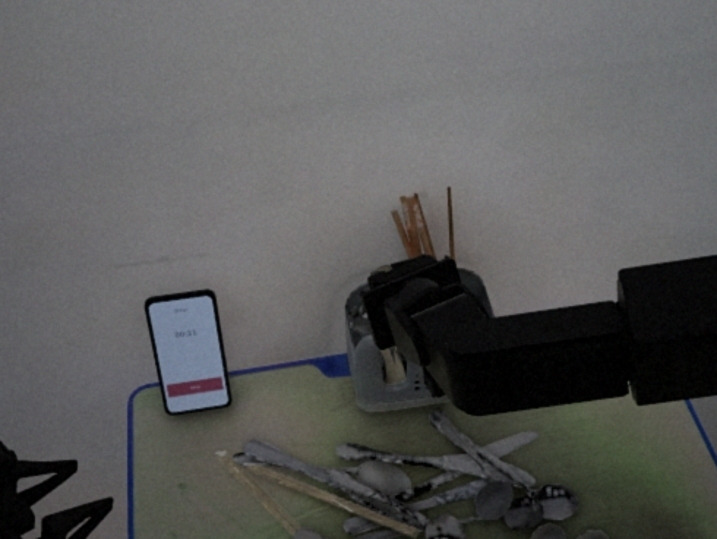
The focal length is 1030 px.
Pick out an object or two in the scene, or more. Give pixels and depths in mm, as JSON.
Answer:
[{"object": "table knife", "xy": [461, 465], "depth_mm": 1175}, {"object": "phone", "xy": [199, 346], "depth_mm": 1191}, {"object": "spoon", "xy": [376, 479], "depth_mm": 1162}]

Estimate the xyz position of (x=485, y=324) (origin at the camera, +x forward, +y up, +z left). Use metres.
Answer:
(0.899, -0.048, -0.111)

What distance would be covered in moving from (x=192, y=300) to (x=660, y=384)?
1.765 ft

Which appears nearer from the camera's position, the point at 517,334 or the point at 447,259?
the point at 517,334

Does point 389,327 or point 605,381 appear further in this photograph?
point 389,327

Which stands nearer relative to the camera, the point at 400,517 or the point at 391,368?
the point at 400,517

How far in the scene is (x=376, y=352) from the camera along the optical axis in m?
1.143

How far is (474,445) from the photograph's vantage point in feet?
3.899

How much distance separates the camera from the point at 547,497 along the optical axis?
3.770 ft

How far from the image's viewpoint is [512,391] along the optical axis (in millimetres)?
891

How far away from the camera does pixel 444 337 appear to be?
90.9 centimetres

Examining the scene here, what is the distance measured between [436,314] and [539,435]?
338 mm

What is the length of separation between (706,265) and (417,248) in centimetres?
36.4

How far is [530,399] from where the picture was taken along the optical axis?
0.893m

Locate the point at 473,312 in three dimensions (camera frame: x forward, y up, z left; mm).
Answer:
(928, -39, -104)

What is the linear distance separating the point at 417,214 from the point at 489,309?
15.6 centimetres

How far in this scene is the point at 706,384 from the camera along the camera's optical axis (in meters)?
0.864

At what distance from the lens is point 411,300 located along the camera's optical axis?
971mm
